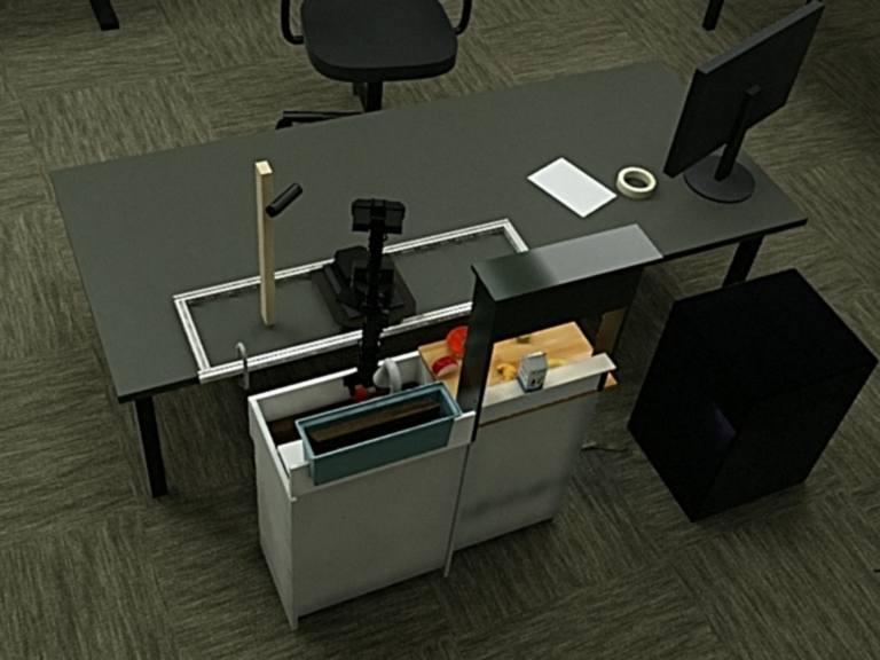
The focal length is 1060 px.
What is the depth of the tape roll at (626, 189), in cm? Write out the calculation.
True size ≈ 9.8 cm
Opposite edges: (617, 177), (652, 188)
Size in the image = √((652 − 617)² + (188 − 177)²) = 37 px
Distance = focal length × true size / size in the image = 1060 × 9.8 / 37 = 280.8 cm
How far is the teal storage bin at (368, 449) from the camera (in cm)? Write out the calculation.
True size ≈ 31.9 cm
Opposite edges: (303, 454), (460, 410)
Size in the image = √((460 − 303)² + (454 − 410)²) = 163 px
Distance = focal length × true size / size in the image = 1060 × 31.9 / 163 = 207.4 cm
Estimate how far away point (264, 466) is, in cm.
227.4
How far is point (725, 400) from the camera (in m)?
2.499
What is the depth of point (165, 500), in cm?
268.1
